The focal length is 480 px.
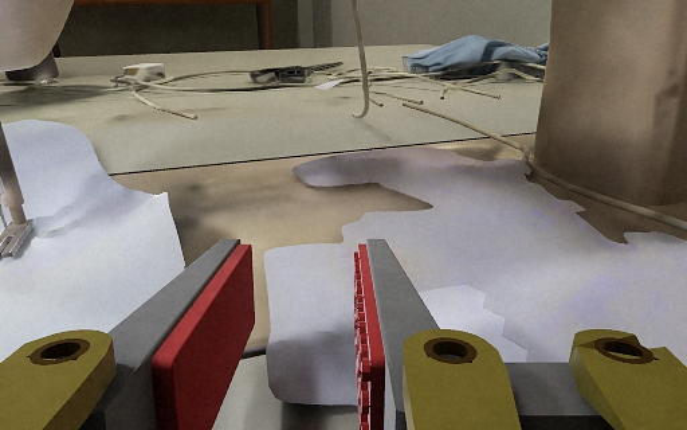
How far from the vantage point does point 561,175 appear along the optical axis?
0.27 meters

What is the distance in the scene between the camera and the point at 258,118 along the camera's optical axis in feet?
1.35

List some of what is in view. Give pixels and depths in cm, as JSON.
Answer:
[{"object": "thin hooked rod", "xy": [360, 116], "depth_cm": 37.8}, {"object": "black-handled scissors", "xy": [262, 75], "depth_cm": 61.1}]

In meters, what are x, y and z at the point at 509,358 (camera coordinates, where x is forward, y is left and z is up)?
(0.122, -0.042, -0.037)

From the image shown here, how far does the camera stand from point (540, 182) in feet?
0.85

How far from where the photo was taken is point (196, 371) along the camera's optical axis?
0.07 metres

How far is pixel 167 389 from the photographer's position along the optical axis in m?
0.06

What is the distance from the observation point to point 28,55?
16.0 centimetres

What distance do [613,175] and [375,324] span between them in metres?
0.22

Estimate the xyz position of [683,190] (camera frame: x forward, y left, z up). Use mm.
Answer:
(229, -164, 12)

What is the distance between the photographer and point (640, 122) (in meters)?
0.22

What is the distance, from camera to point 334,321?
0.14m

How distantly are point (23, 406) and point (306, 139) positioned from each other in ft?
1.02

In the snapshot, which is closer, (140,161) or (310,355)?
(310,355)

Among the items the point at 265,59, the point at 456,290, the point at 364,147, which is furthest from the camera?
the point at 265,59

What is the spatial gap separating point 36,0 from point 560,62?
248 millimetres

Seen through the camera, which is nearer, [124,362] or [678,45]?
[124,362]

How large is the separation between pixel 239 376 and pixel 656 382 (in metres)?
0.10
